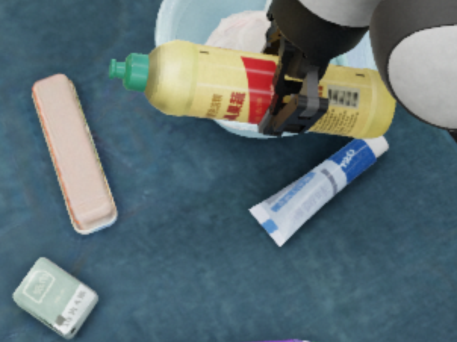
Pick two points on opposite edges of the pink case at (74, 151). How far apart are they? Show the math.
Physical size ≈ 4.3 cm
Endpoints: (54, 158), (92, 145)
Size in the image = √((92 − 54)² + (158 − 145)²) = 40 px
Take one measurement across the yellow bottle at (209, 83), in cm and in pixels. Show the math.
Physical size ≈ 5.9 cm
Endpoints: (204, 117), (215, 47)
Size in the image = √((215 − 204)² + (117 − 47)²) = 71 px
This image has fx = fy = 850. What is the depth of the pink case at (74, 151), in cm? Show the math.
Depth = focal length × physical size ÷ size in the image = 850 × 4.3 ÷ 40 = 91.4 cm
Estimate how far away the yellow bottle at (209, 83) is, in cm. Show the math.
Depth = focal length × physical size ÷ size in the image = 850 × 5.9 ÷ 71 = 70.6 cm
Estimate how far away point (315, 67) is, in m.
0.640
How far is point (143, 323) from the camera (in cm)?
86.6
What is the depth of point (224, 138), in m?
0.961
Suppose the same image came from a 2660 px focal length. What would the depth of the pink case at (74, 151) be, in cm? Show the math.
Depth = focal length × physical size ÷ size in the image = 2660 × 4.3 ÷ 40 = 285.9 cm
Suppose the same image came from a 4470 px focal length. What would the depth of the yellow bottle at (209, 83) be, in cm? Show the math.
Depth = focal length × physical size ÷ size in the image = 4470 × 5.9 ÷ 71 = 371.5 cm
